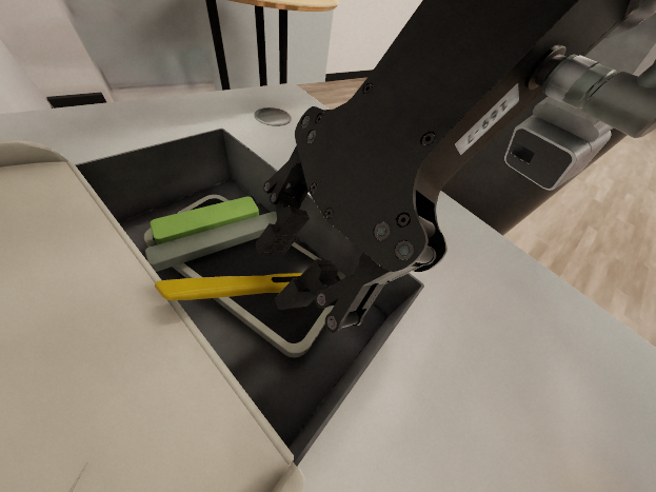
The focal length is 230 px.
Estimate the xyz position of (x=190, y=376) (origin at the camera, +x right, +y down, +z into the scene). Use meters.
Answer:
(-0.055, 0.052, 0.092)

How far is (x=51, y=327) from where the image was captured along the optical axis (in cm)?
9.1

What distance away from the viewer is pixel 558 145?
0.134 metres

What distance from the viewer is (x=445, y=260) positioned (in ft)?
0.793

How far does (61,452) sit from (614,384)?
34.9 centimetres

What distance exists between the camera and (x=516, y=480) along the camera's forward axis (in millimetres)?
143

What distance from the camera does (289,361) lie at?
0.522 ft

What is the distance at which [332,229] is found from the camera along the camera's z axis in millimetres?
182

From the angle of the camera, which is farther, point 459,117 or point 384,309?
point 384,309

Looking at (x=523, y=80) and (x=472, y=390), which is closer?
(x=523, y=80)

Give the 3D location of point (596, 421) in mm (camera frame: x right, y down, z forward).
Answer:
(203, 132, 170)

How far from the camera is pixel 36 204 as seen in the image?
0.406ft

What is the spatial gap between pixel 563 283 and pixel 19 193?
453 millimetres

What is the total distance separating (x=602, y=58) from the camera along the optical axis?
0.329 feet

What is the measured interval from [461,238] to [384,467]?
8.98 inches

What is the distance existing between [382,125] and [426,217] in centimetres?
3.8

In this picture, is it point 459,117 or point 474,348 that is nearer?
point 459,117
